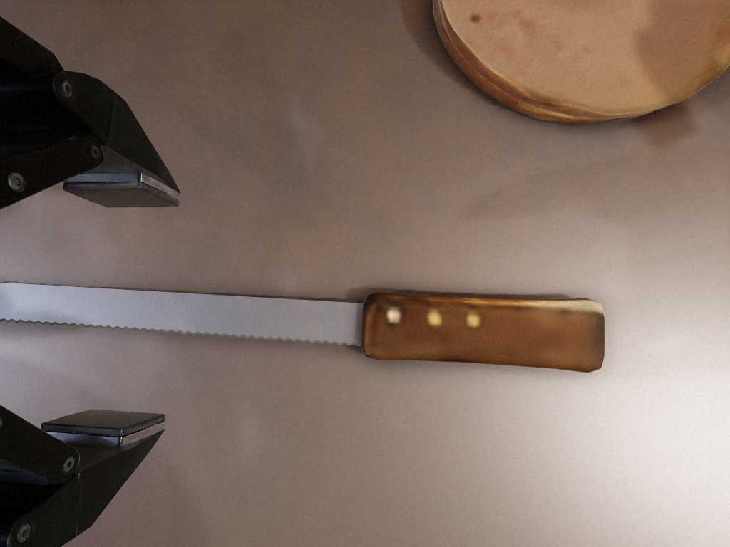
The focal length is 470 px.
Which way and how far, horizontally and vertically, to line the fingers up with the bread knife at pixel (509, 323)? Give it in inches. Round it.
right by 6, then down by 0
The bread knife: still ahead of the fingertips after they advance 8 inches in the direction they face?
No
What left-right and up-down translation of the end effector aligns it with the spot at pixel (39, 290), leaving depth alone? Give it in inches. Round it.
left by 4, then up by 0
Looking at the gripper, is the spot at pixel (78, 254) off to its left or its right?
left
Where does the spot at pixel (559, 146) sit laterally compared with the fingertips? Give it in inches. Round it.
right by 7
